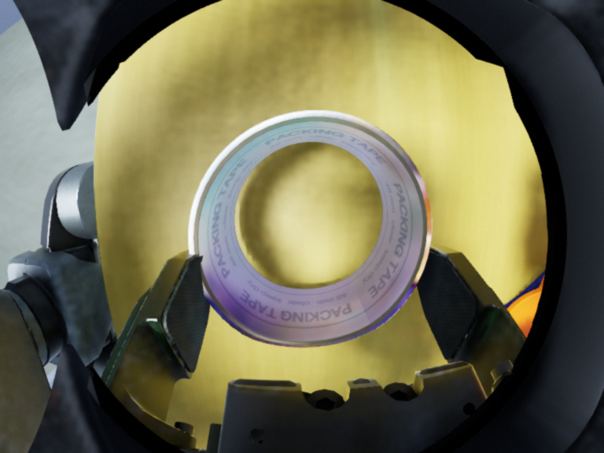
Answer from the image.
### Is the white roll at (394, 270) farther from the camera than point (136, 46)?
yes

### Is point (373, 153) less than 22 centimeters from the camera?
yes

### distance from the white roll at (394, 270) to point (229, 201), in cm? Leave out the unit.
7.8

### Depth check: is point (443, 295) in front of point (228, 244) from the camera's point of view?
yes

